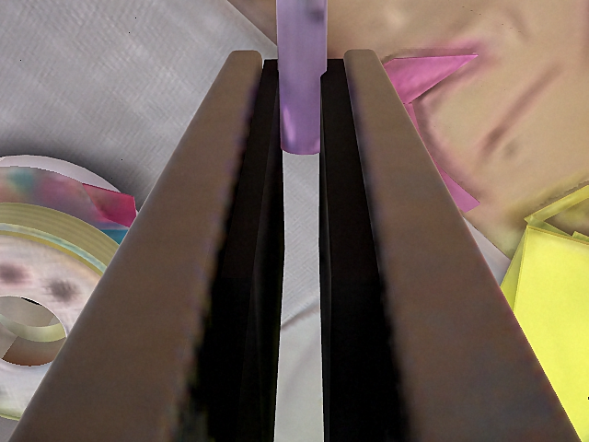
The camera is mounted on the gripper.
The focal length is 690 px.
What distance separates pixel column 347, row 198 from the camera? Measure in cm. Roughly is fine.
It's about 5 centimetres away.
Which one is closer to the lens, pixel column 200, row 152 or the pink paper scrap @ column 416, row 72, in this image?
Pretty sure it's pixel column 200, row 152.
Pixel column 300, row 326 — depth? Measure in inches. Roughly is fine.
I'd estimate 7 inches.
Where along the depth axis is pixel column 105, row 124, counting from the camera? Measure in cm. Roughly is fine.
Roughly 14 centimetres from the viewpoint.
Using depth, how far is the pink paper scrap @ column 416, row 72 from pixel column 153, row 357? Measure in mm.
About 114 millimetres, straight-line.
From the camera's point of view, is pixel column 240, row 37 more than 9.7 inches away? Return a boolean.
false
